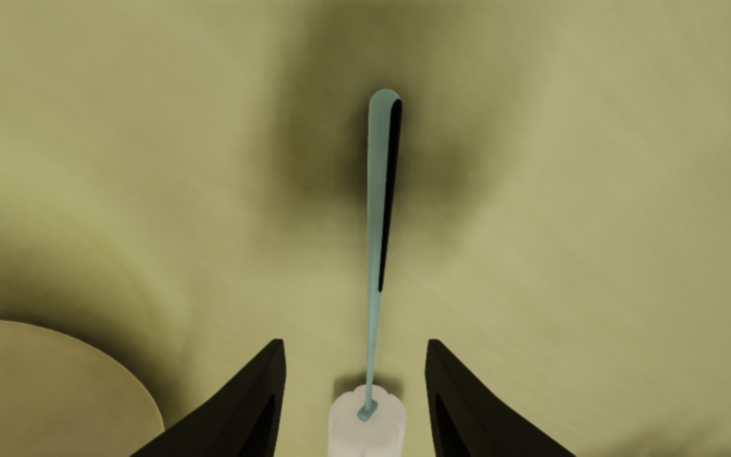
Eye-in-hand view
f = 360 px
Query: I need to know which of the surface at <468, 307> and the surface at <444, 61> is farther from the camera.
(1) the surface at <444, 61>
(2) the surface at <468, 307>
Result: 2
Query: Depth to the sponge cup brush located at <355, 422>, please.
(1) 30.7 centimetres
(2) 20.7 centimetres
Result: 2
Query: From the camera's viewpoint, is the surface at <233, 372> closer in than the surface at <88, 171>?
(1) Yes
(2) No
Result: 2
Query: Can you estimate how far the sponge cup brush located at <355, 422> is from the surface at <62, 80>?
(1) 13.8 centimetres
(2) 22.2 centimetres
Result: 2
Query: How far into the scene is the surface at <324, 220>, counting from the camera?
(1) 8.4 centimetres
(2) 18.2 centimetres
Result: 2
Query: Range to the surface at <420, 161>?
(1) 33.0 centimetres
(2) 126.8 centimetres
(3) 64.7 centimetres
(4) 16.9 centimetres
Result: 4
Query: What's the camera's distance to the surface at <62, 80>?
(1) 15.2 centimetres
(2) 7.4 centimetres
Result: 1
